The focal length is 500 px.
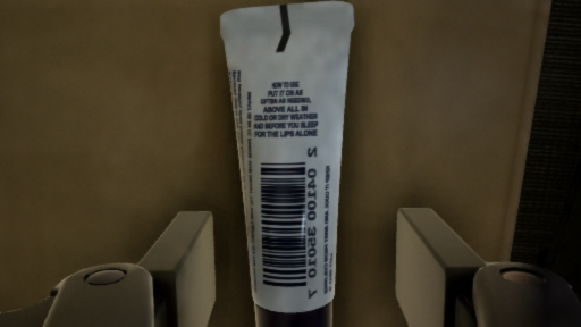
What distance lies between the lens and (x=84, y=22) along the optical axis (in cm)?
10.8

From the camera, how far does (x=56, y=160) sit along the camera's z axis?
0.370ft

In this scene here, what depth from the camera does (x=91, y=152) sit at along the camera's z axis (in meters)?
0.11

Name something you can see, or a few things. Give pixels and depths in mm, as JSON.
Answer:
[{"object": "white tube", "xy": [278, 164], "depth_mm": 99}]

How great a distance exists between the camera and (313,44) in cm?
10.1

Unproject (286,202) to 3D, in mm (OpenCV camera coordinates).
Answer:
(-1, 8, 99)

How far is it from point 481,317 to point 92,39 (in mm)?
94

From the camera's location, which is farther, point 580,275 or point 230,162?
point 580,275

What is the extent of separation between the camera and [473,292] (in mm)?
67

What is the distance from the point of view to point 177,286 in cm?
7.5

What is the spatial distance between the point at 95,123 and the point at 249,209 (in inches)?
1.59

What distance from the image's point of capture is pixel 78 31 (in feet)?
0.35

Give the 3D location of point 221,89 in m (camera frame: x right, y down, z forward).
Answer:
(-0.015, -0.017, 0.111)

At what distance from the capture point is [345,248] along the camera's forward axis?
0.386ft

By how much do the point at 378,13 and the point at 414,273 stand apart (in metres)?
0.06

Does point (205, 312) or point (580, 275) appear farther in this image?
point (580, 275)

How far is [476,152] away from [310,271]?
48 mm
